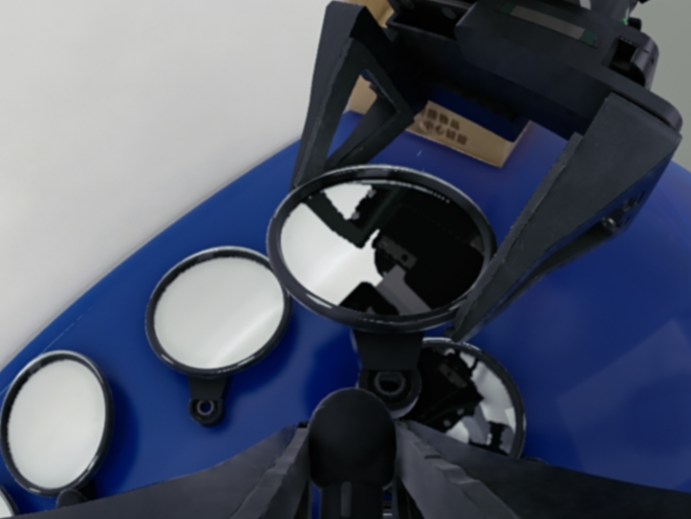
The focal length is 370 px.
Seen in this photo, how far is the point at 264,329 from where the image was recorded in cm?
17.2

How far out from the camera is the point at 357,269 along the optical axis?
11.2cm

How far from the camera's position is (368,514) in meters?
0.055

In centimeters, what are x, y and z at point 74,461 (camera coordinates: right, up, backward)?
(-12.4, -9.3, -11.7)

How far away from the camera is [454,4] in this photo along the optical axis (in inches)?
3.88

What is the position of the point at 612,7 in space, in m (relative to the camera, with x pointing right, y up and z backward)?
(0.095, 0.089, -0.083)

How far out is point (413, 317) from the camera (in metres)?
0.097

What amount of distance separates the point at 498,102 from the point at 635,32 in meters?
0.068

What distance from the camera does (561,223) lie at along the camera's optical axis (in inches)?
2.99

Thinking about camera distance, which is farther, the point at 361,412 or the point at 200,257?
the point at 200,257

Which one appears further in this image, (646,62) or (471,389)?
(471,389)

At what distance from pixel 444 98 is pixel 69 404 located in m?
0.233

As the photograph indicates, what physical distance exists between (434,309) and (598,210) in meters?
0.053

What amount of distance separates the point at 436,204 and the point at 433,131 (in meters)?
0.201

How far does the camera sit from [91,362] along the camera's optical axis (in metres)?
0.150

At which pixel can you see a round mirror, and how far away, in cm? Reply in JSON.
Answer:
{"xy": [417, 226], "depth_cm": 12.5}

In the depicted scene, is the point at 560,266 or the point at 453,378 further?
the point at 453,378

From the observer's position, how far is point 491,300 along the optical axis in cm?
9.1
